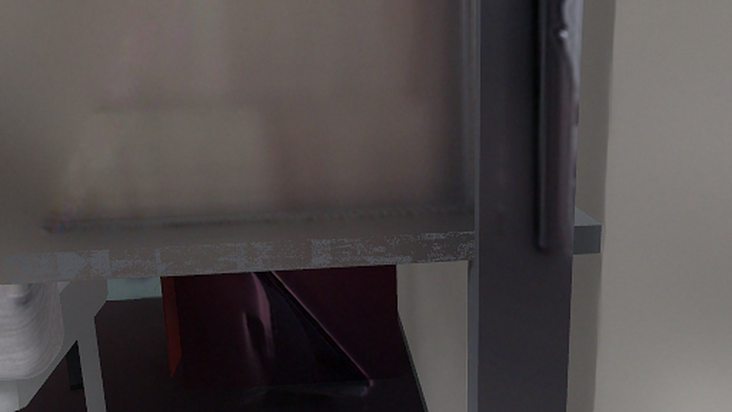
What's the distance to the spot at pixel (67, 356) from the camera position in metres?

Approx. 1.79 metres

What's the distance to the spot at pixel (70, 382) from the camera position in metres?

Approx. 1.80 metres

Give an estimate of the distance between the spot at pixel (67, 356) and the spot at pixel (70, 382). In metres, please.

Approx. 0.07 metres

